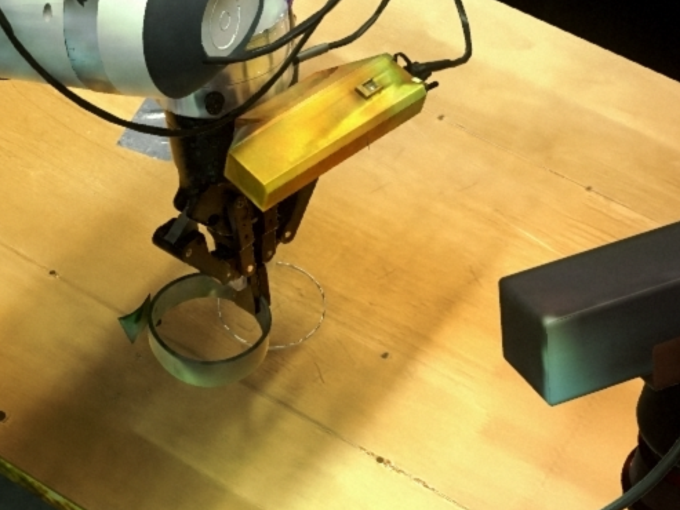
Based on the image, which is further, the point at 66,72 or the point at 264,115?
the point at 264,115

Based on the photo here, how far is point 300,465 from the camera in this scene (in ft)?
3.646

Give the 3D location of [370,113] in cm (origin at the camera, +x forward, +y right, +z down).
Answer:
(95.1, 1.8, -8.3)

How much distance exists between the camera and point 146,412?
1.133m

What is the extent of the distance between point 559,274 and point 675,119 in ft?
2.514

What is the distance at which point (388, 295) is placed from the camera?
47.44 inches

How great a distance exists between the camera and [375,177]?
1278mm

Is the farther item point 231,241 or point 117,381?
point 117,381

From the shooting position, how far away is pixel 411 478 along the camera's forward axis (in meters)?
1.108

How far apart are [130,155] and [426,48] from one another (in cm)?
27.2

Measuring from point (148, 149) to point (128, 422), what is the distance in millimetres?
255

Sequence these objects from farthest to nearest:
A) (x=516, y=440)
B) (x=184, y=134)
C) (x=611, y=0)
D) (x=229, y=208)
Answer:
(x=611, y=0)
(x=516, y=440)
(x=229, y=208)
(x=184, y=134)

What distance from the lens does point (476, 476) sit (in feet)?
3.648

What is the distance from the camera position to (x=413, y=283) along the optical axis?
47.77 inches

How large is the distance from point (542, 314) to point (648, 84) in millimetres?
817

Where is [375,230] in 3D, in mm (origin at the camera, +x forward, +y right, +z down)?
(1243, 27, -18)

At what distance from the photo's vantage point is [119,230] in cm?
123.3

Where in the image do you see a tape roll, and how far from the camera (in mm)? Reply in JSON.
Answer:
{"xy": [195, 286], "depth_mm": 1103}
